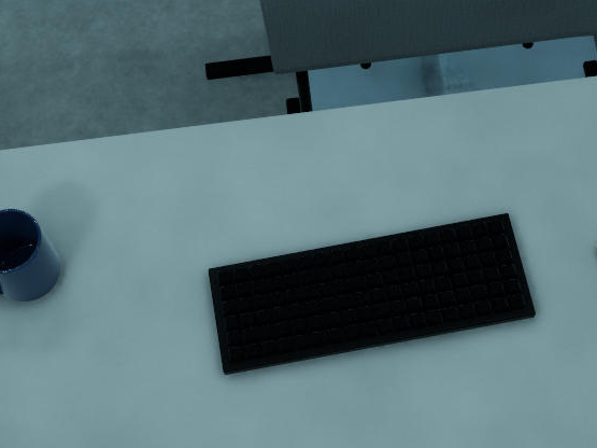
What's the depth to the desk mug at pixel (20, 261)?
About 1.44 m

What distance separates the computer keyboard at pixel (259, 304) from the camera?
About 1.38 m

Find out if the spot at pixel (87, 257) is farther than 3 m from the camera
Write 1 for yes and 0 for no.
0

I'm trying to figure out if the spot at pixel (25, 402) or the spot at pixel (45, 47) is closer to the camera. Which?
The spot at pixel (25, 402)

what depth is the spot at pixel (198, 221) at
About 1.45 m

How far from the camera would you say the spot at pixel (343, 435) is?
About 1.33 m

